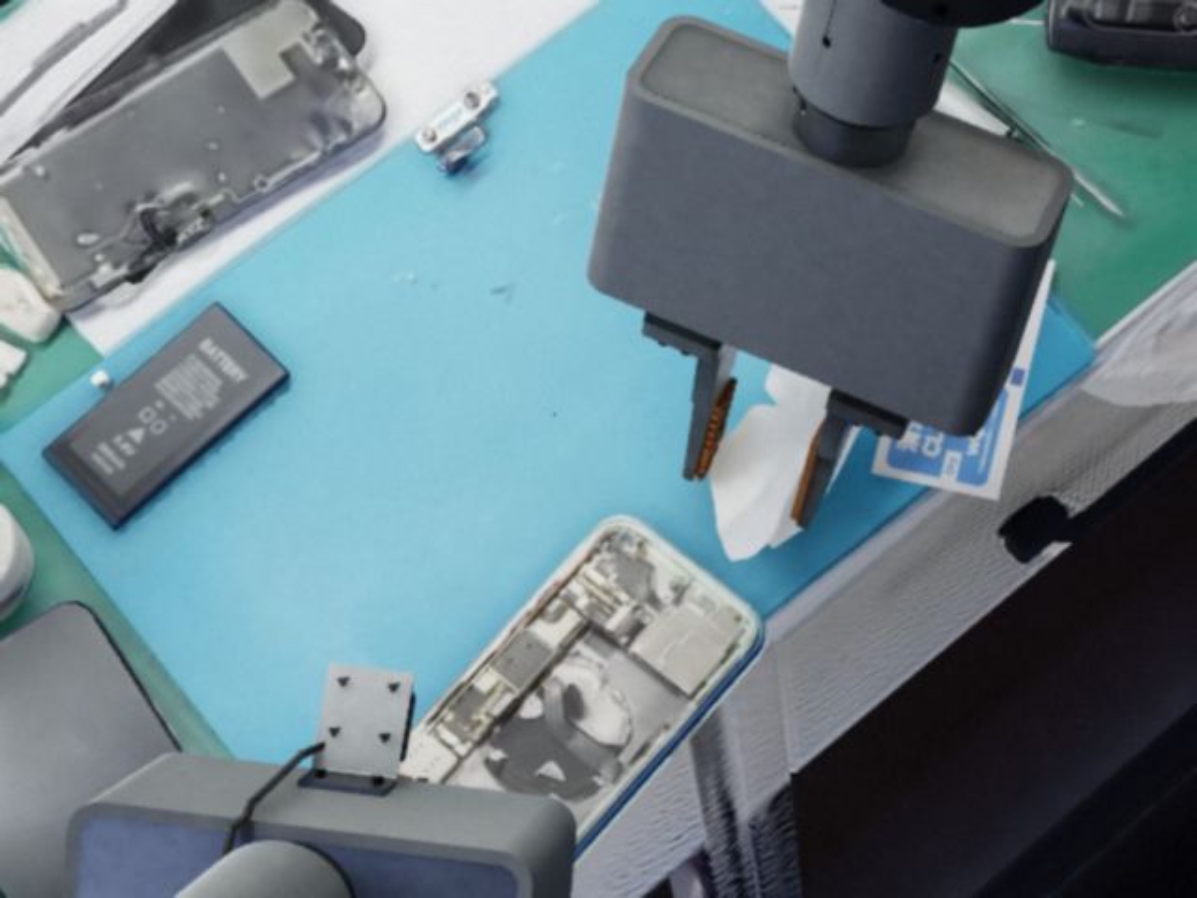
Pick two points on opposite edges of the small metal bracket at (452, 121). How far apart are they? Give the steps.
Physical size ≈ 3.6 cm
Opposite edges: (419, 148), (494, 89)
Size in the image = √((494 - 419)² + (148 - 89)²) = 95 px
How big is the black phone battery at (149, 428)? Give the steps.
Physical size ≈ 8.4 cm
Opposite edges: (76, 492), (254, 338)
Size in the image = √((254 - 76)² + (492 - 338)²) = 235 px
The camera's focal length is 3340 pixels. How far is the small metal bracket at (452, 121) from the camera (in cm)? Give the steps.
Depth = focal length × physical size / size in the image = 3340 × 3.6 / 95 = 126.6 cm
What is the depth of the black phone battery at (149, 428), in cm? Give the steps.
Depth = focal length × physical size / size in the image = 3340 × 8.4 / 235 = 119.4 cm
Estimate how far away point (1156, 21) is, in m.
1.190
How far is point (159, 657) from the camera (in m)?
1.158
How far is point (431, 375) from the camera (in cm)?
119.2
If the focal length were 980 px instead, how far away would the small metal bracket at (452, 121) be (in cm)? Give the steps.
Depth = focal length × physical size / size in the image = 980 × 3.6 / 95 = 37.1 cm
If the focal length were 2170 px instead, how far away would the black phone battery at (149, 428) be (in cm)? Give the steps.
Depth = focal length × physical size / size in the image = 2170 × 8.4 / 235 = 77.6 cm
